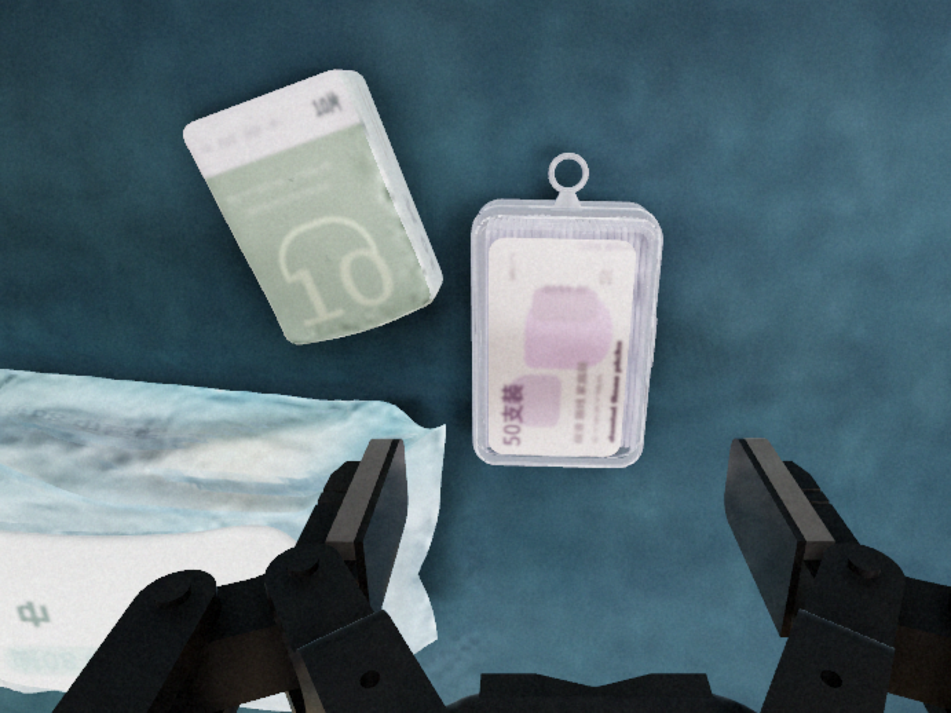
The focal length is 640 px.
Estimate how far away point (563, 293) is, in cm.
19.4
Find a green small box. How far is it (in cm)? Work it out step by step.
Position in the image: (329, 174)
Edge pixels: (268, 93), (363, 331)
Apparent size = sqrt((363 - 268)^2 + (331 - 93)^2) = 256 px
Actual size: about 7.2 cm
Depth = focal length * actual size / apparent size = 640 * 7.2 / 256 = 18.0 cm
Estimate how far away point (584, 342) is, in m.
0.199
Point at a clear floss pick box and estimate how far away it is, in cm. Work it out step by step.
Position in the image: (596, 300)
Edge pixels: (472, 307), (656, 312)
Apparent size = sqrt((656 - 472)^2 + (312 - 307)^2) = 184 px
Actual size: about 5.6 cm
Depth = focal length * actual size / apparent size = 640 * 5.6 / 184 = 19.5 cm
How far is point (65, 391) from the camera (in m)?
0.224
